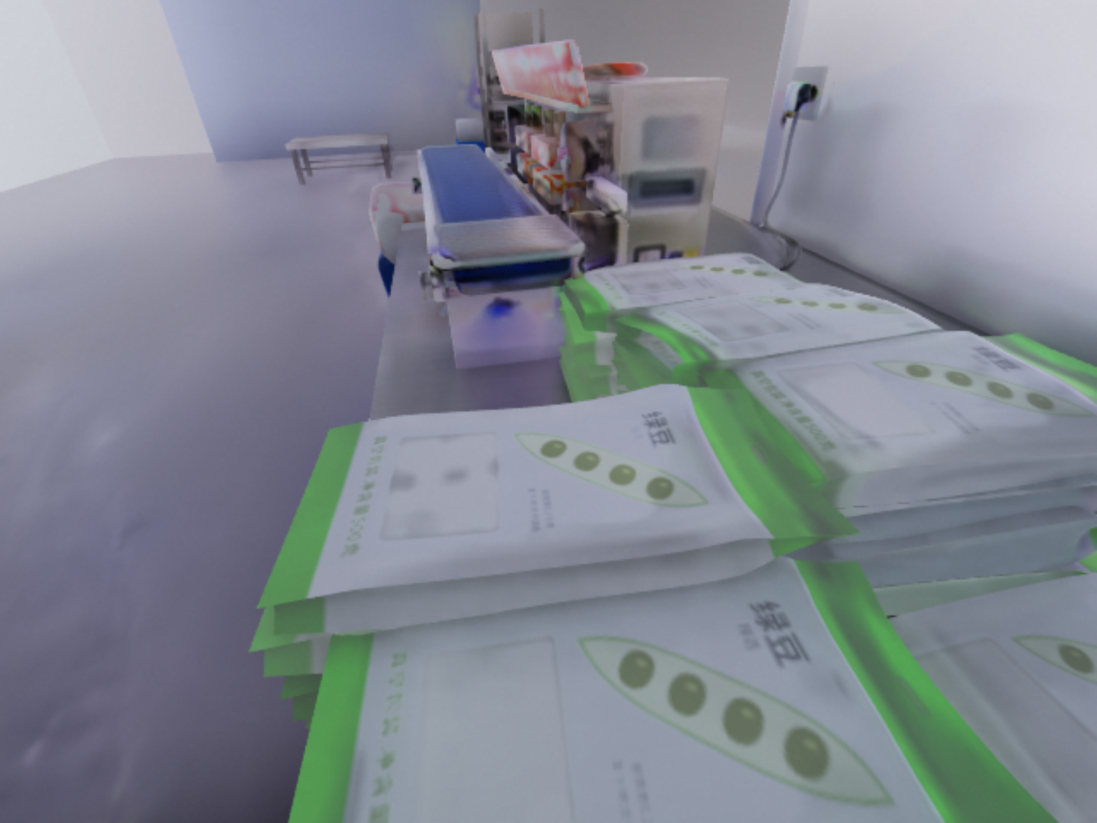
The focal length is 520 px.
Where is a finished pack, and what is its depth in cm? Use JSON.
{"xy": [665, 283], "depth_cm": 51.7}
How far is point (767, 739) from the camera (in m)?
0.192
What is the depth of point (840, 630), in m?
0.238
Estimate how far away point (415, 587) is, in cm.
24.4
